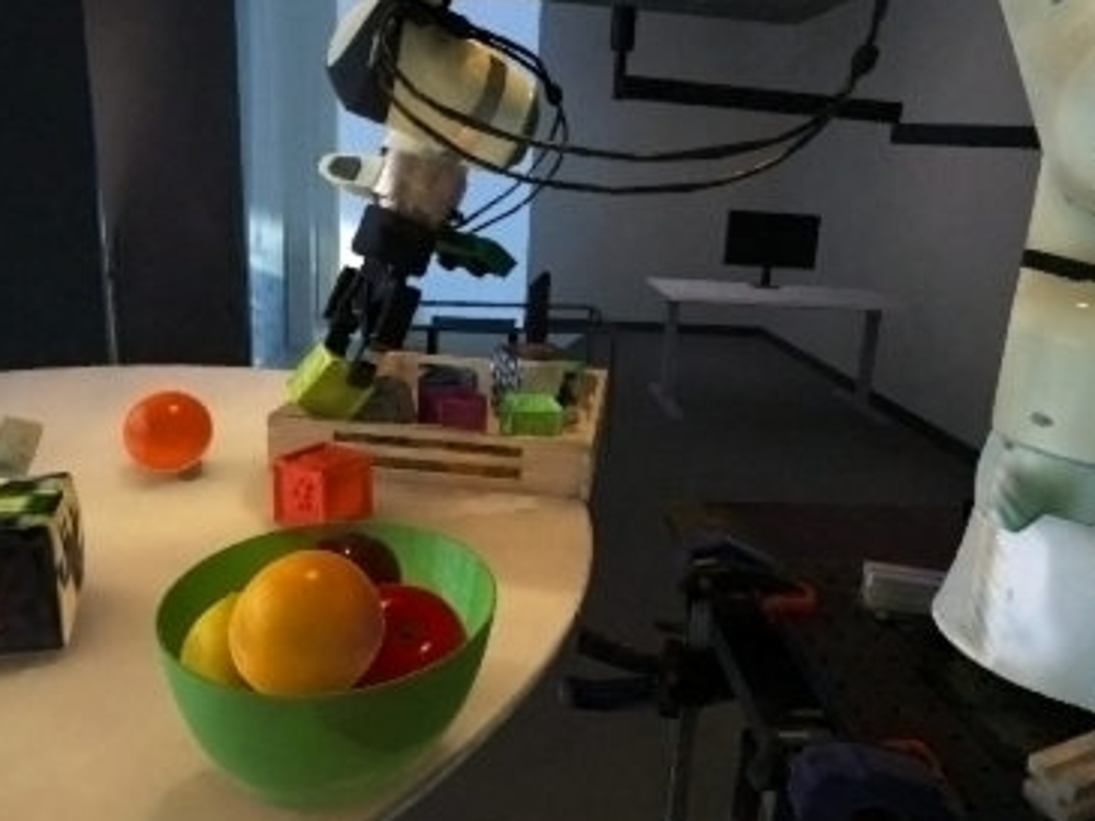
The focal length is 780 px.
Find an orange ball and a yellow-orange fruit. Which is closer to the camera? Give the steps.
Orange ball: pixel (154, 440), depth ~ 67.0 cm
Yellow-orange fruit: pixel (326, 627), depth ~ 29.8 cm
Comparison: 29.8 < 67.0
Closer: yellow-orange fruit
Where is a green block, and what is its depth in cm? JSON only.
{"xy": [314, 386], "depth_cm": 71.8}
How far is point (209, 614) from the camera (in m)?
0.350
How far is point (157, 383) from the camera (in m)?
0.970
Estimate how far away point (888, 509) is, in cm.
82.4
